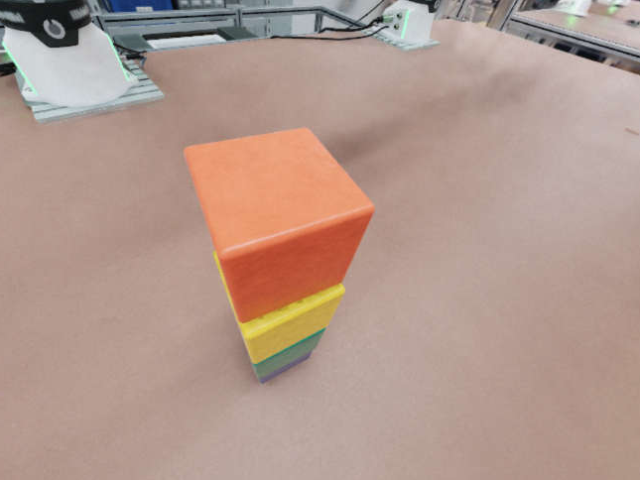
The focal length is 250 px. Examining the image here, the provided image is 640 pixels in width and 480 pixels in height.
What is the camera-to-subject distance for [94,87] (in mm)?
420

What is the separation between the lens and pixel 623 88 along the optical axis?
0.923 m

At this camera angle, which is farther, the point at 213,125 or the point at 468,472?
the point at 213,125

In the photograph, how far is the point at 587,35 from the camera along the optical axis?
1.534 meters

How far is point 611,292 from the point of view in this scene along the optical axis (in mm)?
352

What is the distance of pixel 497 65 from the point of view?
91.3cm

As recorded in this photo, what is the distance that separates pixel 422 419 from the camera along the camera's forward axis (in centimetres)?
22.9

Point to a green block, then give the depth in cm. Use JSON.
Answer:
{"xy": [301, 347], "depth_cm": 16.7}

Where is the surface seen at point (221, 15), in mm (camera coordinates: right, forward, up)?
(-540, 1311, 1219)

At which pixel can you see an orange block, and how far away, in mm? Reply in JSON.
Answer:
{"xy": [259, 231], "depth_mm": 67}

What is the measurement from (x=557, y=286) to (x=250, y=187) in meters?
0.426

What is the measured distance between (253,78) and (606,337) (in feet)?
2.504

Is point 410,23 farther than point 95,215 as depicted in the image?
Yes

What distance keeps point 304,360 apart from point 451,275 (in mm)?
214

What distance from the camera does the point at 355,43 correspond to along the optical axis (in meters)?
0.879

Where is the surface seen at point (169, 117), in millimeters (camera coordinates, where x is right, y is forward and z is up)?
(-287, 454, 232)

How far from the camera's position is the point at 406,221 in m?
0.376

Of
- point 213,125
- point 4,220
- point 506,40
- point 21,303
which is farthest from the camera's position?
point 506,40

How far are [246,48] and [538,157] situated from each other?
0.796 meters
